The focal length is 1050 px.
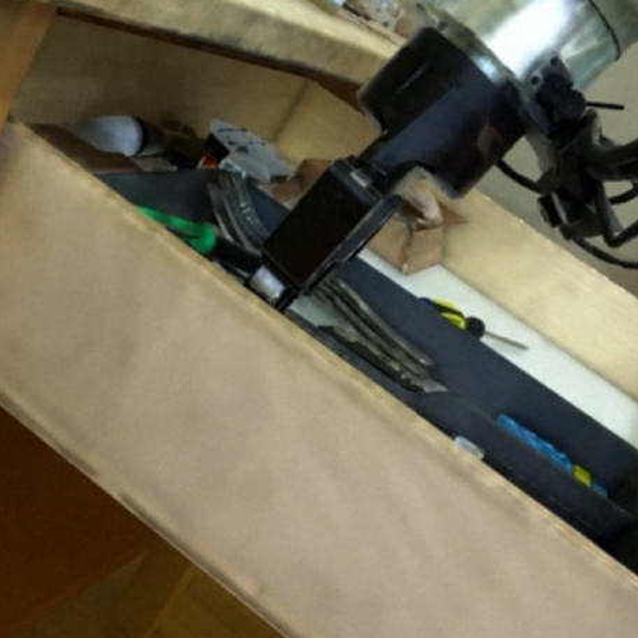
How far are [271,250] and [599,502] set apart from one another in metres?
0.314

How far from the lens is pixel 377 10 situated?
112.7 cm

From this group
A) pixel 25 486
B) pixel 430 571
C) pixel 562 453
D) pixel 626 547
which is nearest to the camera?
pixel 430 571

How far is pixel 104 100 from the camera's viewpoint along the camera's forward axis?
0.885 metres

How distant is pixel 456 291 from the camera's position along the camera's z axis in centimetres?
114.3

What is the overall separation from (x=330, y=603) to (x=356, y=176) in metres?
0.190

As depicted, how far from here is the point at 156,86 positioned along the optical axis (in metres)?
0.945

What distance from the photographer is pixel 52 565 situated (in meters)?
1.098

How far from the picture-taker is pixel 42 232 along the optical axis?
1.594 feet

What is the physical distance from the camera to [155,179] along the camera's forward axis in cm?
72.4

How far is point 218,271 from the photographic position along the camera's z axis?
0.465 metres

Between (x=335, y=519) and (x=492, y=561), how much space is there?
0.070 m

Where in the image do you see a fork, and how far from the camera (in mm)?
(419, 357), 780 mm

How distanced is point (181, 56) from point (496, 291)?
0.458 meters

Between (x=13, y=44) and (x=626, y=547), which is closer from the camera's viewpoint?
(x=13, y=44)

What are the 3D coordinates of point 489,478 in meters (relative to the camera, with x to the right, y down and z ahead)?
(0.070, 0.066, 0.429)

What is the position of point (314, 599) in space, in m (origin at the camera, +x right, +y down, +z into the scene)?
(-0.002, 0.125, 0.464)

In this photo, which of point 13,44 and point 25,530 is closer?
point 13,44
